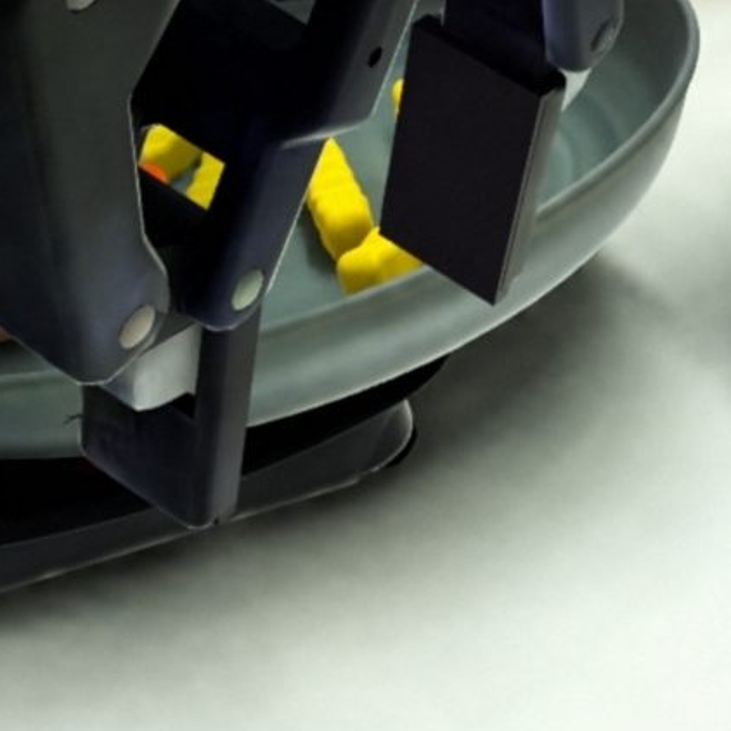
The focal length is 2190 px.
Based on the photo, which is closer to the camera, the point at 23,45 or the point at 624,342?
the point at 23,45

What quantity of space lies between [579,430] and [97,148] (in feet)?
1.00

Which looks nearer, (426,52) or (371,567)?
(426,52)

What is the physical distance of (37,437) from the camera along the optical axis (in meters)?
0.44

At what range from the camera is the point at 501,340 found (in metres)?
0.54

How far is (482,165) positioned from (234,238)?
7.1 centimetres

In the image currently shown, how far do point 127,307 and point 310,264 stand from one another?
0.968 ft

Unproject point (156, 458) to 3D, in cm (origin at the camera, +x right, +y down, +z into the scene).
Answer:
(-2.5, 1.1, 26.5)

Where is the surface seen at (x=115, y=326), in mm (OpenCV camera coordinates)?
(-25, -4, 218)

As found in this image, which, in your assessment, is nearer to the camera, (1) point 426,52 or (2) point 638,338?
(1) point 426,52

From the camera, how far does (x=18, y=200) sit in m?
0.20

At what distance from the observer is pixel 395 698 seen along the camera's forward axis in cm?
42.0

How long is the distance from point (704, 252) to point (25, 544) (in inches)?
7.59

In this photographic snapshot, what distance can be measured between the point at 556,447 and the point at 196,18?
274mm

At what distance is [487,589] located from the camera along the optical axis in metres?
0.45

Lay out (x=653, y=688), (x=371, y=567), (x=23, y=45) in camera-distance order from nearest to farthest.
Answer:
(x=23, y=45) → (x=653, y=688) → (x=371, y=567)

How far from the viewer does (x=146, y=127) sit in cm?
24.6

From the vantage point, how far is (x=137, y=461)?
0.879ft

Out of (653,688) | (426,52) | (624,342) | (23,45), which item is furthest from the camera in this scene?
(624,342)

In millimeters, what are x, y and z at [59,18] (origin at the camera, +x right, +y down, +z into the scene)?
(-26, -29, 183)

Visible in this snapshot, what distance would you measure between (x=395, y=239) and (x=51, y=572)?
195 millimetres

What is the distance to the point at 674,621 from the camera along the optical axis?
0.42m

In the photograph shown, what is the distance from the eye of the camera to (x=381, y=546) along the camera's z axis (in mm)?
468
